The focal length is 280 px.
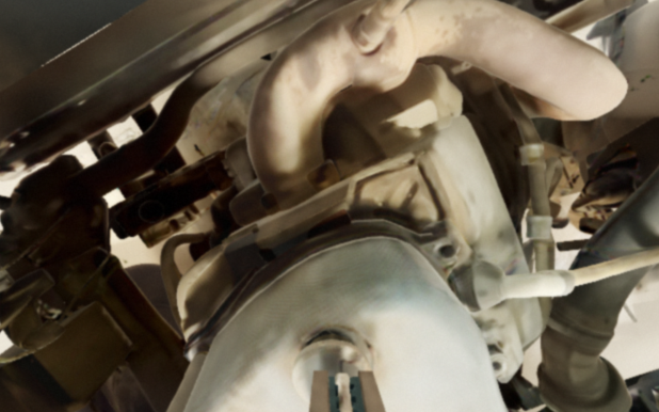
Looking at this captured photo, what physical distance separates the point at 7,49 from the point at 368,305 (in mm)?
355

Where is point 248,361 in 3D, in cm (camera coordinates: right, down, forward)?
(-3.5, 6.7, 12.2)

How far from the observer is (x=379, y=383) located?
11.7 centimetres

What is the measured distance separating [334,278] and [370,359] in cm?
3.6

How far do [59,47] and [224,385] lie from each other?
33.7cm

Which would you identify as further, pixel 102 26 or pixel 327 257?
pixel 102 26

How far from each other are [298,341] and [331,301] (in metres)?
0.021

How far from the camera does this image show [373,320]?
11.5 centimetres

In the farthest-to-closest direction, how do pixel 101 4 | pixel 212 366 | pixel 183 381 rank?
pixel 101 4, pixel 183 381, pixel 212 366

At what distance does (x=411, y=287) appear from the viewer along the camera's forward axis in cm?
12.0

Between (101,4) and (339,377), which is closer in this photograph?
(339,377)

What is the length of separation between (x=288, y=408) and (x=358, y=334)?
0.043 meters

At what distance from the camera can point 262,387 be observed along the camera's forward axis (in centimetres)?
11.8

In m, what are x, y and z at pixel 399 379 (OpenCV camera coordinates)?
(0.028, 0.070, 0.117)

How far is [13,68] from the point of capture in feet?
0.818

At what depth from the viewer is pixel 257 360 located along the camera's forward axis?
0.121 meters

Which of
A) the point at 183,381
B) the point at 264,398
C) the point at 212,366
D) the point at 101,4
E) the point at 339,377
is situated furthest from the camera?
the point at 101,4

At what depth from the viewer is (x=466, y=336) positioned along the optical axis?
0.374ft

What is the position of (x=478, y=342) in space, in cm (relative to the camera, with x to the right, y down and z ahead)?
(5.8, 5.4, 11.5)

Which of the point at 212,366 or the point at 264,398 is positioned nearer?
the point at 264,398

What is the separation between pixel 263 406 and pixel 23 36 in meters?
0.336

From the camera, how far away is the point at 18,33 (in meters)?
0.216

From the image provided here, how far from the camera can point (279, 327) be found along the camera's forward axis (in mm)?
124
